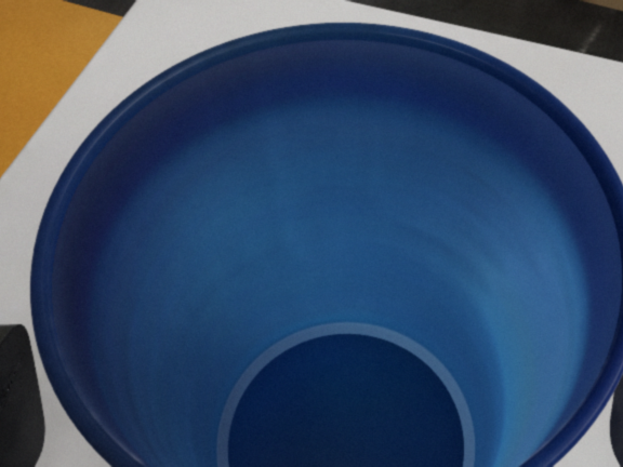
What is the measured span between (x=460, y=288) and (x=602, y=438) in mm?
49

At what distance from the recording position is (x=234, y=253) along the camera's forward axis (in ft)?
0.489

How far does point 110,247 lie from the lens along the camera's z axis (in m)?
0.117

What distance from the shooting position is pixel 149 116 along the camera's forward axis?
11.6 cm

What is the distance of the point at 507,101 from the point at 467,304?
4.9 cm

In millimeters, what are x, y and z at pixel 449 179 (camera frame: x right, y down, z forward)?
(24, -9, 135)

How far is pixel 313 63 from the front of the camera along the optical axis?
0.406 feet

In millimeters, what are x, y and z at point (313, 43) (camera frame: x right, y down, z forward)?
(0, -29, 121)

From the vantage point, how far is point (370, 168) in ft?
0.462

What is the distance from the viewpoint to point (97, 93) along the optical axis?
23.1 cm

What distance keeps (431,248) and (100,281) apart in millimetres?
64

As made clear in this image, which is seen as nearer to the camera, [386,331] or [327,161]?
[327,161]

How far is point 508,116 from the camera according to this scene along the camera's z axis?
0.384 feet

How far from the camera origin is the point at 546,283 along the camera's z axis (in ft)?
0.402

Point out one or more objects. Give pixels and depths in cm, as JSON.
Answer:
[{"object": "blue cup", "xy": [416, 292], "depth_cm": 16.3}]

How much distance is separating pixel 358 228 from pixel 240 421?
5.0 cm

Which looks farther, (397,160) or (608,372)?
(397,160)

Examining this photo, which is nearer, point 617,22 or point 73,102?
point 73,102
